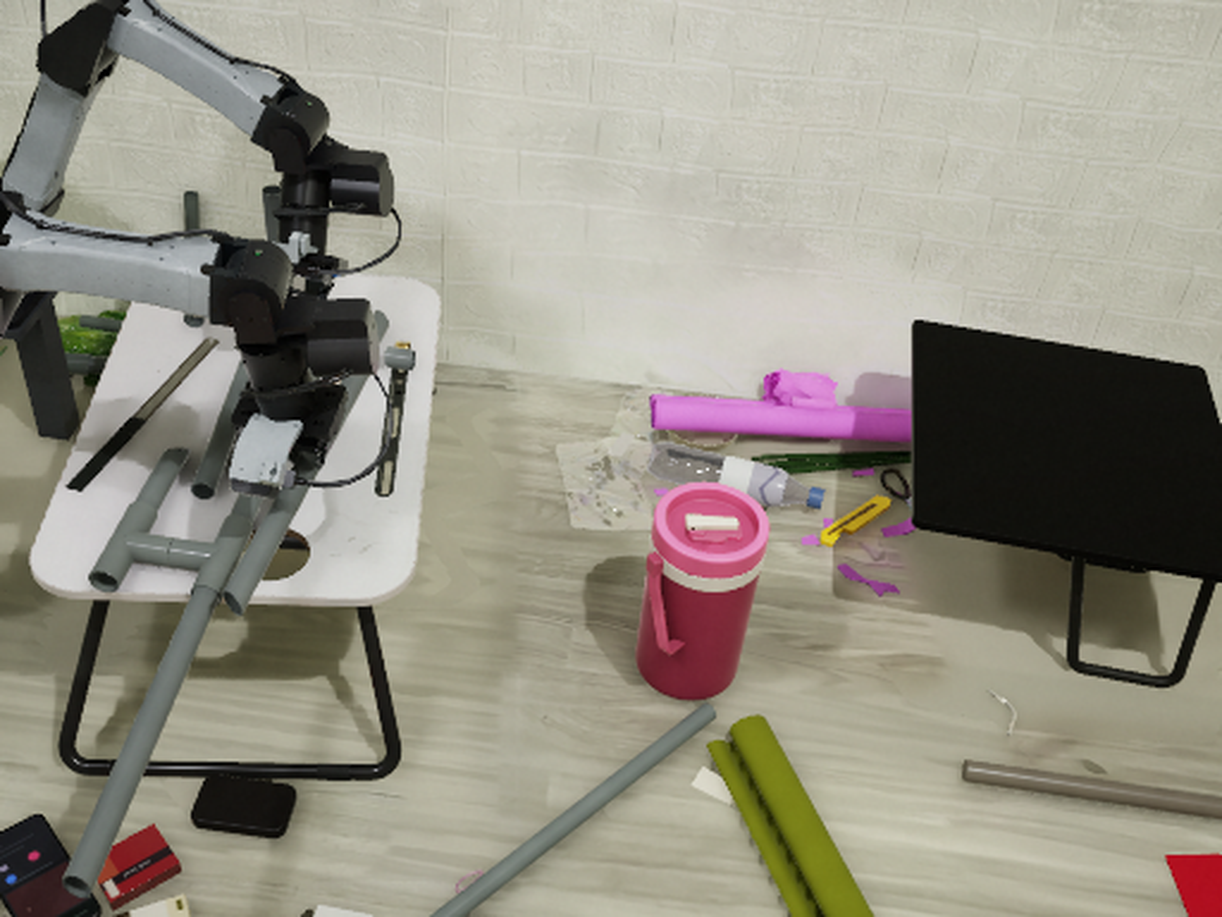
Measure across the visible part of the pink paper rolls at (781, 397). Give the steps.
True size: about 10.1 cm
Endpoints: (779, 434), (783, 370)
Size in pixels = sqrt((783 - 779)^2 + (434 - 370)^2) = 64 px
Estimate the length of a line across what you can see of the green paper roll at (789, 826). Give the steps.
True size: about 7.8 cm
Endpoints: (756, 845), (817, 811)
Size in pixels = sqrt((817 - 756)^2 + (845 - 811)^2) = 70 px
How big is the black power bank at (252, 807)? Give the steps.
True size: about 10.6 cm
Endpoints: (196, 799), (292, 813)
Size in pixels = sqrt((292 - 196)^2 + (813 - 799)^2) = 97 px
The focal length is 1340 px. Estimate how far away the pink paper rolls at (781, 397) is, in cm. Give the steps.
Distance from the camera = focal length * true size / size in pixels = 1340 * 10.1 / 64 = 211.5 cm
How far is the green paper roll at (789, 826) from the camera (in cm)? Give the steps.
Distance from the camera = focal length * true size / size in pixels = 1340 * 7.8 / 70 = 149.3 cm
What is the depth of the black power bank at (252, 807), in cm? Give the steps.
Distance from the camera = focal length * true size / size in pixels = 1340 * 10.6 / 97 = 146.4 cm
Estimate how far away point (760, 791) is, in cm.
151.8
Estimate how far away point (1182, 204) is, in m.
1.846
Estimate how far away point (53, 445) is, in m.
1.883
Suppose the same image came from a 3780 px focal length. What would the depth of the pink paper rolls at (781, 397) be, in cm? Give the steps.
Distance from the camera = focal length * true size / size in pixels = 3780 * 10.1 / 64 = 596.5 cm
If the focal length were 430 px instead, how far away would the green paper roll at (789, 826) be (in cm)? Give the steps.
Distance from the camera = focal length * true size / size in pixels = 430 * 7.8 / 70 = 47.9 cm
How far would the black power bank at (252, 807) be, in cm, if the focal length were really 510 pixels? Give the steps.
Distance from the camera = focal length * true size / size in pixels = 510 * 10.6 / 97 = 55.7 cm
